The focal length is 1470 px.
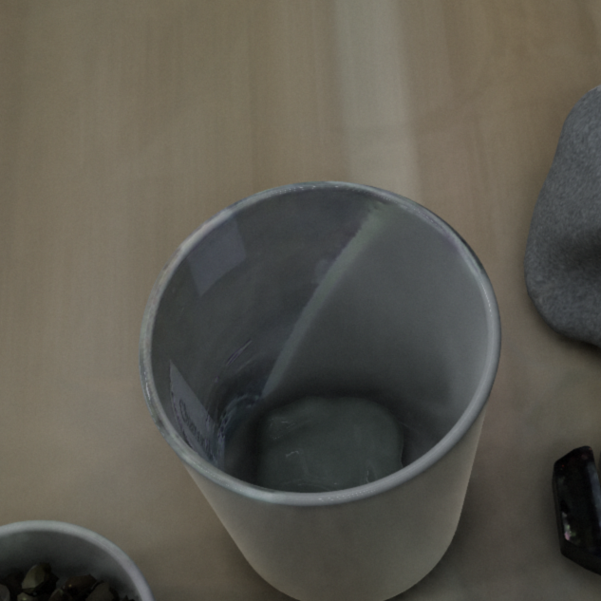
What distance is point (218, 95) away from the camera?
59.5 cm

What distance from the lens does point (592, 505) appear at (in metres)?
0.477

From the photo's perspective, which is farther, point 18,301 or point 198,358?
point 18,301

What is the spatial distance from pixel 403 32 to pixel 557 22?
0.204 feet

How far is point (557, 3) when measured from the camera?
1.970 feet

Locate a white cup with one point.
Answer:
(333,384)

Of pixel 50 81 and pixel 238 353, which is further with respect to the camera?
pixel 50 81

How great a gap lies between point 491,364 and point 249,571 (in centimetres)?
14.4

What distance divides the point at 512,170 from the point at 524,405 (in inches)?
3.91

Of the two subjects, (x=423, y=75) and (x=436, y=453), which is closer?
(x=436, y=453)

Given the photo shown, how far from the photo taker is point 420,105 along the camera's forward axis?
0.583 meters

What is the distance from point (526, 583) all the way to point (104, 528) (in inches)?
5.71

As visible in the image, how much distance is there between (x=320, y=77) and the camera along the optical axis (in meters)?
0.594

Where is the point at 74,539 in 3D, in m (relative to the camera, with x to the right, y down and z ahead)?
(-0.070, 0.074, 0.453)

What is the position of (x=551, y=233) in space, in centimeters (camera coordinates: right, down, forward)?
(8.7, -2.3, 51.2)

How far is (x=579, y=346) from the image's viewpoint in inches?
20.66

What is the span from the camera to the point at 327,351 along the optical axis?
492 millimetres

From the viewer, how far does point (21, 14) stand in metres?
0.627
